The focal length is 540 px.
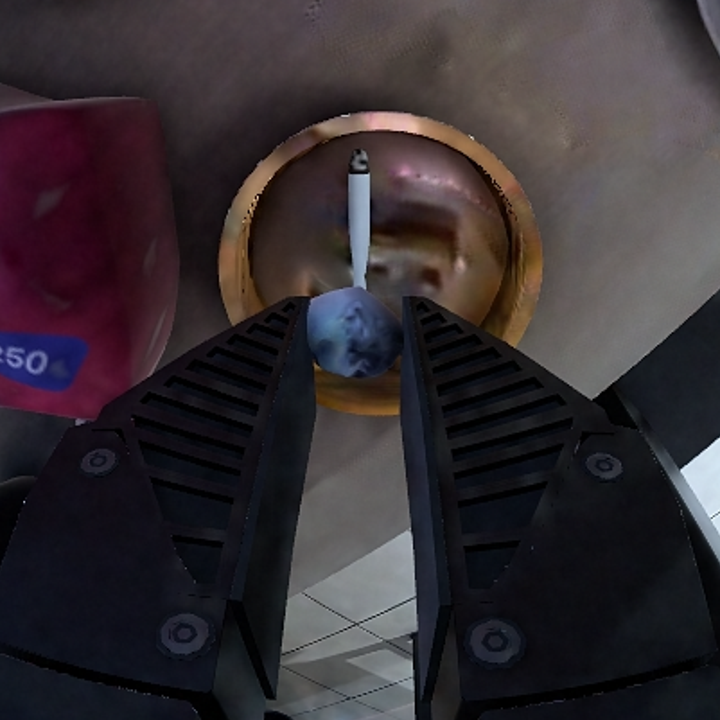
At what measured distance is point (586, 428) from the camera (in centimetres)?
6.6

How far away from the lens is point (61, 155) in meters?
0.105

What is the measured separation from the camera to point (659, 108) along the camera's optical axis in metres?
0.147

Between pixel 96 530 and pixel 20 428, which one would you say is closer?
pixel 96 530

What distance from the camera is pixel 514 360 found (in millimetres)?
80

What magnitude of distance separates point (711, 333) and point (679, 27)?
0.590 metres

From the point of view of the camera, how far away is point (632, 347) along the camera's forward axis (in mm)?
194

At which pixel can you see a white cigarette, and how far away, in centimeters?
(361, 237), 16.4 centimeters

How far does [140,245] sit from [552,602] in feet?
0.454

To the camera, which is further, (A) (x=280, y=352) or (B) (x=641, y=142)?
(B) (x=641, y=142)

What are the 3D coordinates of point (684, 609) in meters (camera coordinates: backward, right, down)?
(-0.041, 0.030, 0.025)

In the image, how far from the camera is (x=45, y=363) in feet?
0.443

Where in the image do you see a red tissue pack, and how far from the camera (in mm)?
(61, 245), 115 mm

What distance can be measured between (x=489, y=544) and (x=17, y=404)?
0.158 m

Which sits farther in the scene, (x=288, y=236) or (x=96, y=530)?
(x=288, y=236)

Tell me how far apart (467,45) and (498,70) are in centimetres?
1.2

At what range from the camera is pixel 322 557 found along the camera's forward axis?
0.845 feet

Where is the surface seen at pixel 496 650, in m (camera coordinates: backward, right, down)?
(-0.040, 0.011, 0.025)

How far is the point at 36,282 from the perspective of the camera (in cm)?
11.9
